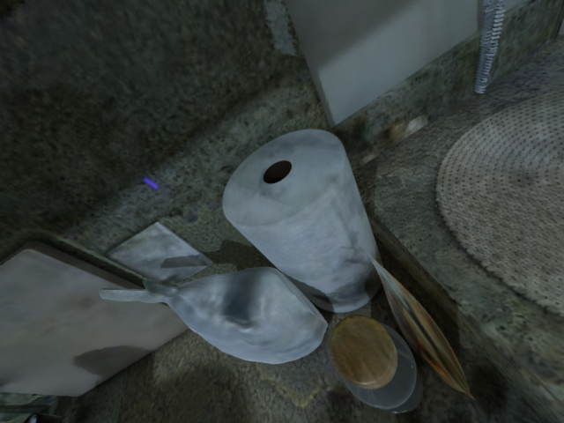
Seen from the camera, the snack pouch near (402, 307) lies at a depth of 25.0 centimeters.
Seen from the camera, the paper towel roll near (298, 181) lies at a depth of 25.8 centimeters.
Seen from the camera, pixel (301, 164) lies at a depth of 27.5 centimeters.
